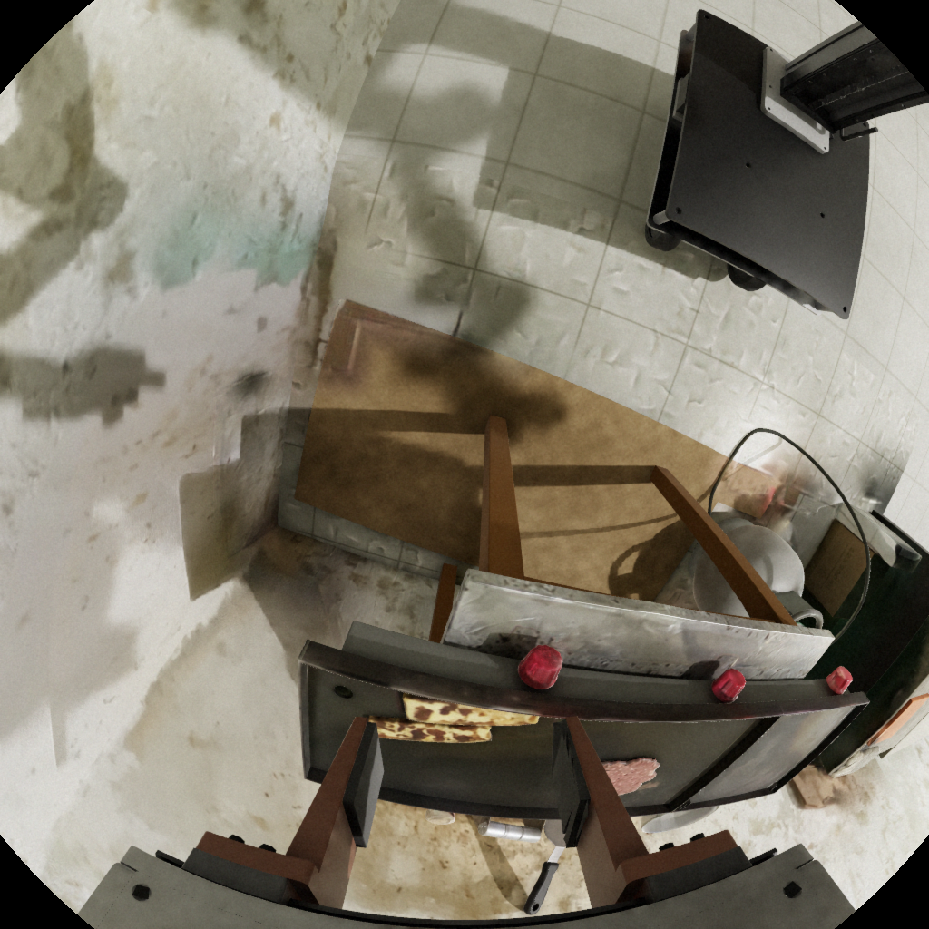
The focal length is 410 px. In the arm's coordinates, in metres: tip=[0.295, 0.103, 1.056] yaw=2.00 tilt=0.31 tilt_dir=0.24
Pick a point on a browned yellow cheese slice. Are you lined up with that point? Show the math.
Browned yellow cheese slice: pixel (398, 728)
Spot straight below the gripper: (487, 355)
Error right in the picture ~ -0.080 m
Error up in the picture ~ -0.268 m
Picture right, in the arm's axes = (cos(yaw), sin(yaw)) = (cos(2.00), sin(2.00)) = (-0.416, 0.909)
Picture up, in the arm's axes = (-sin(yaw), cos(yaw)) = (-0.909, -0.416)
Move = error right * picture right + error up * picture up = -0.080 * (-0.416, 0.909) + (-0.268) * (-0.909, -0.416) = (0.277, 0.039) m
Goal = tip + move = (0.295, 0.103) + (0.277, 0.039) = (0.572, 0.142) m
Distance to move = sqrt(0.277**2 + 0.039**2) = 0.280 m
Lined up (within 0.02 m)? 0.280 >= 0.02, so no
